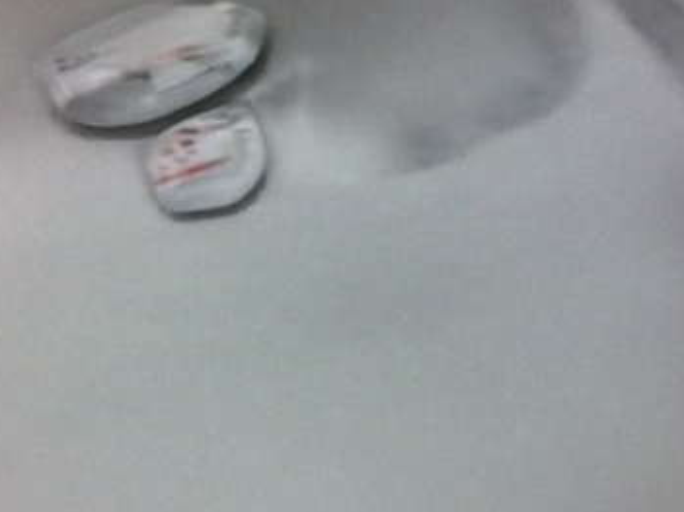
From the small packet at (221,162), how far is the white wrapper at (213,36)? [m] Reply in plain English.
Answer:
About 0.110 meters.
Check whether the distance from the camera to the small packet at (221,162) exceeds 1.9 meters.
Answer:
Nope.
Depth estimate for the white wrapper at (213,36), please. [m] Reply in plain English.
Answer:
I'd estimate 0.895 meters.
